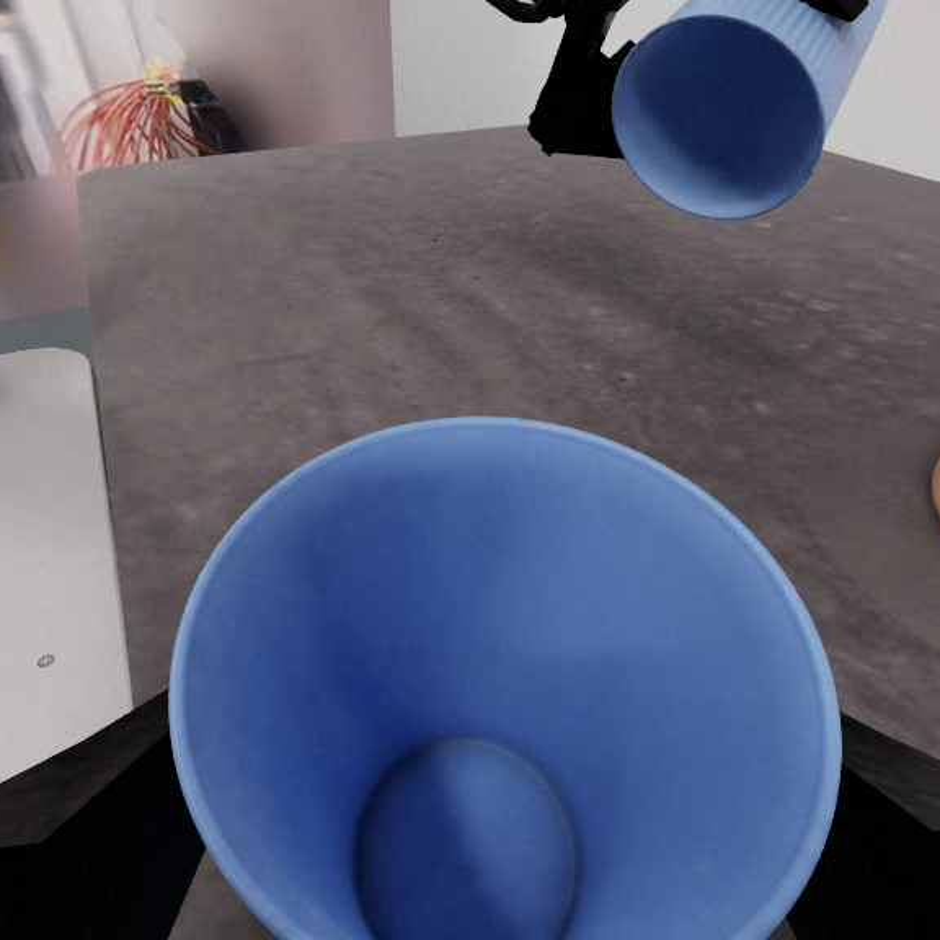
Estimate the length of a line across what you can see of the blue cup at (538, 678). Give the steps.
Physical span ≈ 8.4 cm
Endpoints: (169, 678), (831, 678)
Span in the image = 831 - 169 = 662 px
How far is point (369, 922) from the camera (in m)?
0.14
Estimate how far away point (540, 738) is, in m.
0.16
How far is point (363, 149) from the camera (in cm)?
68.5
